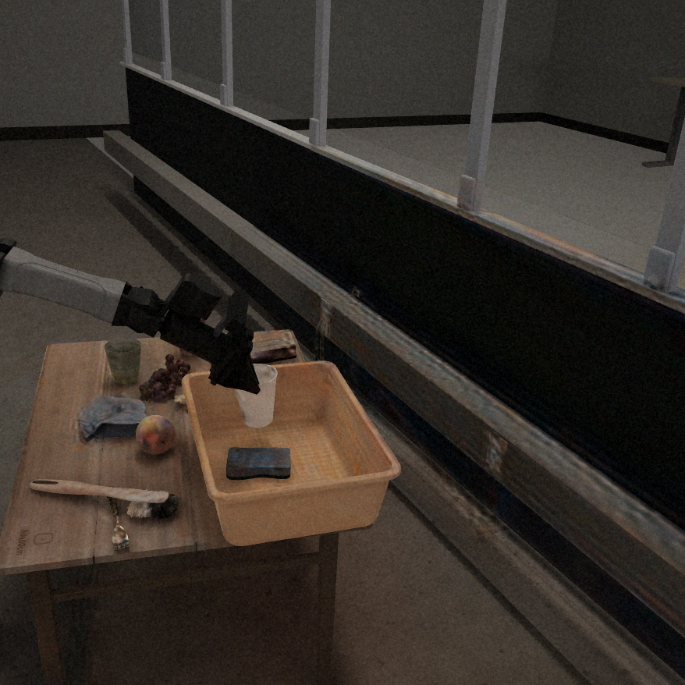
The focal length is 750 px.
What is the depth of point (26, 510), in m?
1.245
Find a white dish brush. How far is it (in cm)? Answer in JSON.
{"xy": [158, 509], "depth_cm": 123.5}
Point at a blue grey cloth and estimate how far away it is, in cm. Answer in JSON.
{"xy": [118, 424], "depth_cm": 143.7}
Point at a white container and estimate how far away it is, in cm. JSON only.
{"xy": [255, 406], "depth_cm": 139.6}
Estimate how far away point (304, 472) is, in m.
1.386
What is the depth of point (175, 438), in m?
1.415
